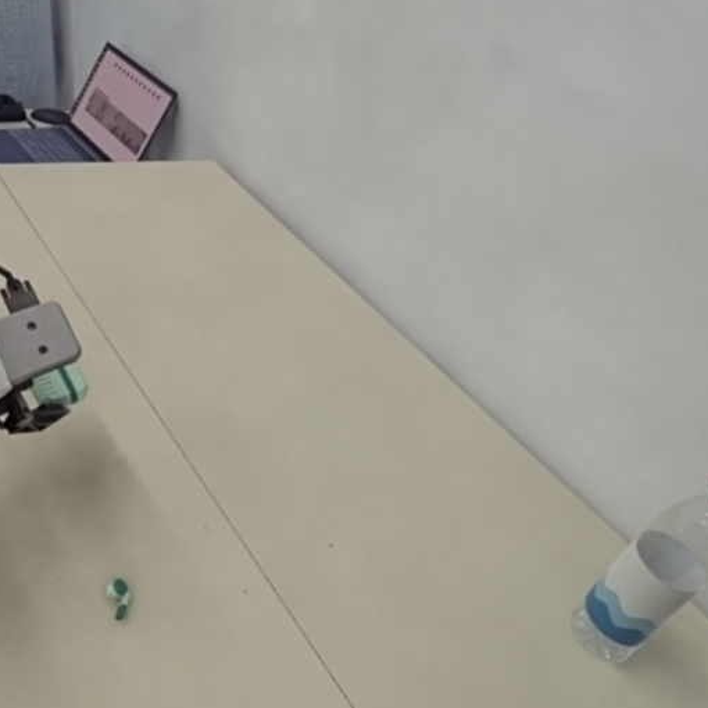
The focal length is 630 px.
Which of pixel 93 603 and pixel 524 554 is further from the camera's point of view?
pixel 524 554

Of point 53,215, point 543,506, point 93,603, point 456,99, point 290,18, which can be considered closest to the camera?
point 93,603

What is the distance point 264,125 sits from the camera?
1.122 m

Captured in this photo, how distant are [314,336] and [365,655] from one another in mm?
457

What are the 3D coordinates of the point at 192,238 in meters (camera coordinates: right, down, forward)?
(-0.256, -0.182, 1.002)

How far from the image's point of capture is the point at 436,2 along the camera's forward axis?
0.790 metres

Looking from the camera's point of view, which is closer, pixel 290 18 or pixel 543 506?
pixel 543 506

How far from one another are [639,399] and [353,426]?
0.320 meters

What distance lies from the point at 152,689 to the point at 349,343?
0.525 metres

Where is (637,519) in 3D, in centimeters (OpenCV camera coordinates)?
(32.3, 19.0, 70.8)

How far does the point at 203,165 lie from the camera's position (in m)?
1.230

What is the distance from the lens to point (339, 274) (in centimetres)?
104.1

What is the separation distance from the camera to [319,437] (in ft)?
2.361

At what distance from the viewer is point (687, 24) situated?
1.912 ft

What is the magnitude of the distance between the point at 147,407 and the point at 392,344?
36.9cm

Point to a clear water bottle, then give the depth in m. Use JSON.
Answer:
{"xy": [660, 590], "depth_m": 0.512}

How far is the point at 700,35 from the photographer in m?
0.577

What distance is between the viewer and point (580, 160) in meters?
0.684
